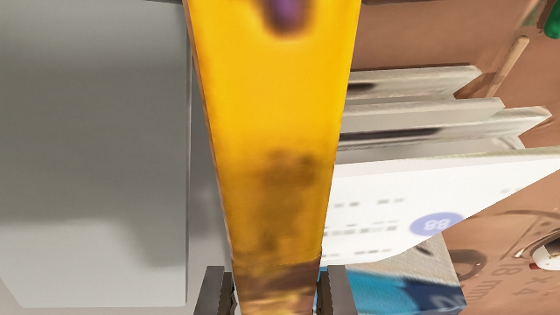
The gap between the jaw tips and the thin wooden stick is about 0.204 m.
